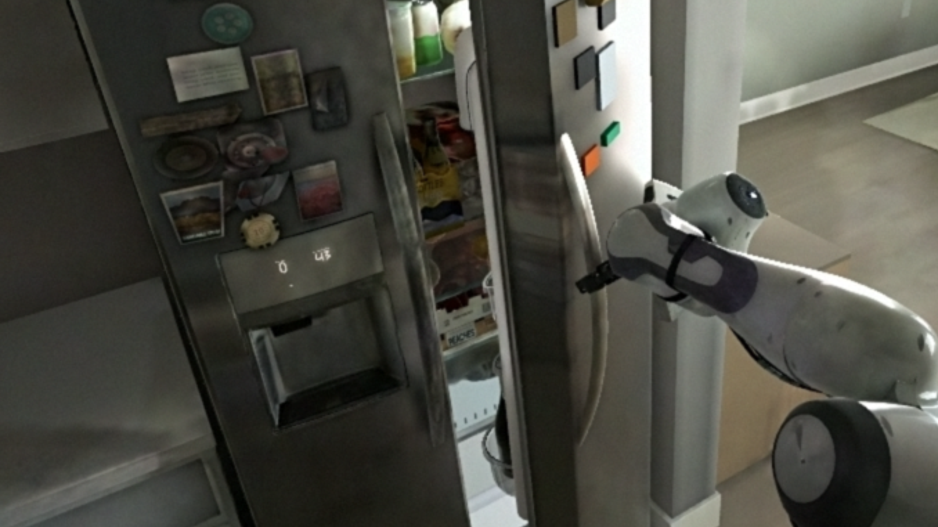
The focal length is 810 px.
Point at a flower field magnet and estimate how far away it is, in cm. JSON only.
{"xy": [321, 176], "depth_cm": 125.1}
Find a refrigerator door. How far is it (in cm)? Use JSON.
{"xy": [360, 365], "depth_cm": 153.4}
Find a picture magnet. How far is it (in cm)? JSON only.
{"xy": [282, 89], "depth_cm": 117.0}
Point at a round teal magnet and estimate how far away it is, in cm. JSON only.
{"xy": [237, 28], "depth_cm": 110.8}
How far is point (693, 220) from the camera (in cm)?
102.6
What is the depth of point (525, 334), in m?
1.35
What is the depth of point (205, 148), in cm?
116.1
